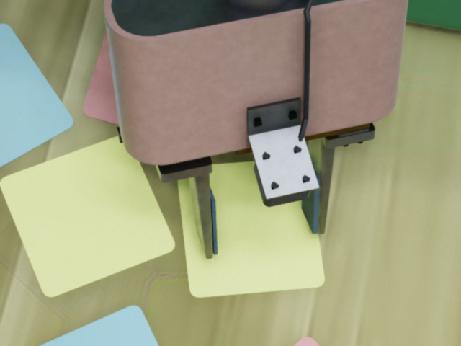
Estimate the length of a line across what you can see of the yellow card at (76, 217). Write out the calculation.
Physical span: about 7.8 cm
Edge pixels: (21, 239), (151, 189)
Span in the image = sqrt((151 - 21)^2 + (239 - 189)^2) = 139 px
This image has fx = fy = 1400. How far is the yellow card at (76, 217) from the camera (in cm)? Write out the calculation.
Depth = focal length * physical span / span in the image = 1400 * 7.8 / 139 = 78.6 cm
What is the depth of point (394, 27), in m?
0.68
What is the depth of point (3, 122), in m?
0.80
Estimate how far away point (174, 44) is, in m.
0.64
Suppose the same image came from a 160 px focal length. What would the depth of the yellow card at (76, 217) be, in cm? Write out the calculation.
Depth = focal length * physical span / span in the image = 160 * 7.8 / 139 = 9.0 cm
